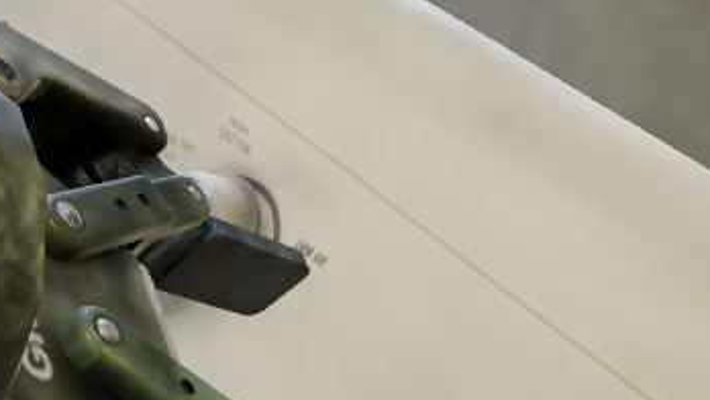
Hey, which is nearer the camera, point (321, 243) or point (186, 239)? Return JSON. Answer: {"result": "point (186, 239)"}
between point (262, 121) and point (566, 278) which is further from camera
Return JSON. Answer: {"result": "point (262, 121)"}
Depth to point (670, 105), please. [cm] Return JSON. Answer: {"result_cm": 75.3}
the depth at point (207, 333) in cm? Return JSON. Answer: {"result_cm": 40.4}
How far is point (566, 278) to point (670, 105) in cm? Return JSON. Answer: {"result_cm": 44.2}
Give the depth of point (262, 23) relative to the camera. [cm] Return JSON. Answer: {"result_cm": 42.9}
Estimate how far point (262, 121) lies from point (207, 333) in the physical scene. [cm] Return JSON. Answer: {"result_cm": 7.3}
